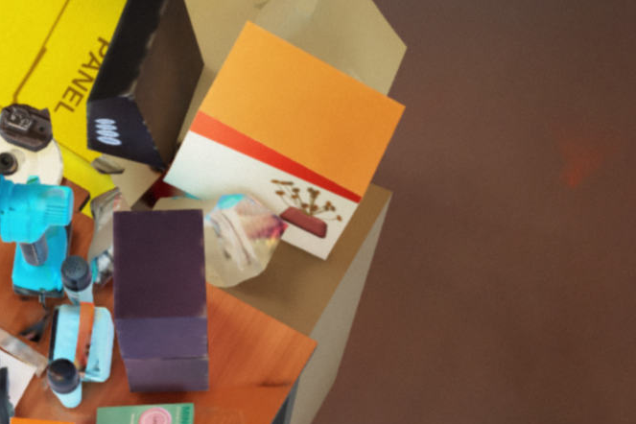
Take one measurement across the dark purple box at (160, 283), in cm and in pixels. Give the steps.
Physical span ≈ 10.5 cm
Edge pixels: (113, 285), (206, 282)
Span in the image = sqrt((206 - 113)^2 + (285 - 282)^2) = 93 px
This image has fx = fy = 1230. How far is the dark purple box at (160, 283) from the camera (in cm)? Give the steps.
Distance = focal length * physical span / span in the image = 1230 * 10.5 / 93 = 138.9 cm
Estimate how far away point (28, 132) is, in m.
1.746
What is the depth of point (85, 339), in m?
1.562
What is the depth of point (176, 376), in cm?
158.2
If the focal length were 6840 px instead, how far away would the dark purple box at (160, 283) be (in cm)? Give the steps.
Distance = focal length * physical span / span in the image = 6840 * 10.5 / 93 = 772.3 cm
